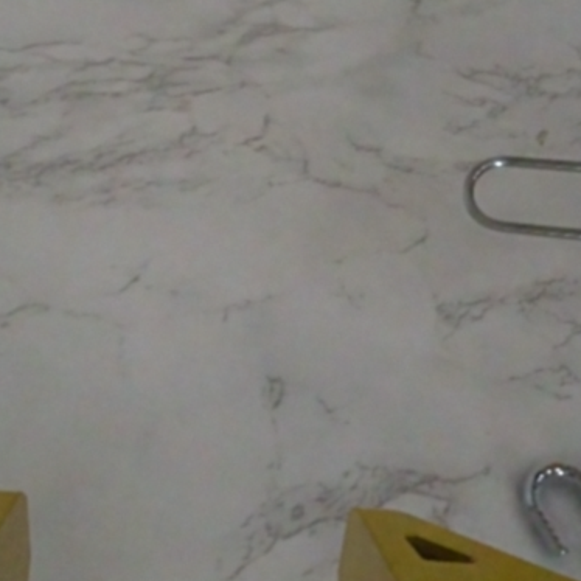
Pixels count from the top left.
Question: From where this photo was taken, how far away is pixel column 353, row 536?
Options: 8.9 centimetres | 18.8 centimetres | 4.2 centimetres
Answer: 8.9 centimetres

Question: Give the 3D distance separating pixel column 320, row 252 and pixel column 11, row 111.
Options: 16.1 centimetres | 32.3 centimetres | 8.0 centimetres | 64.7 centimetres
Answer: 16.1 centimetres

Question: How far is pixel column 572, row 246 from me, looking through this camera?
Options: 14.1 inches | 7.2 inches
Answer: 14.1 inches

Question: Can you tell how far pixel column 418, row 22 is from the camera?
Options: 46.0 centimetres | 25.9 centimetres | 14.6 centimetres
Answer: 46.0 centimetres

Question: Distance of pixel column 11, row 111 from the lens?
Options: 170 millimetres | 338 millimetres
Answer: 338 millimetres

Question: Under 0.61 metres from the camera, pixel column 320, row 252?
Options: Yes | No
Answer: Yes

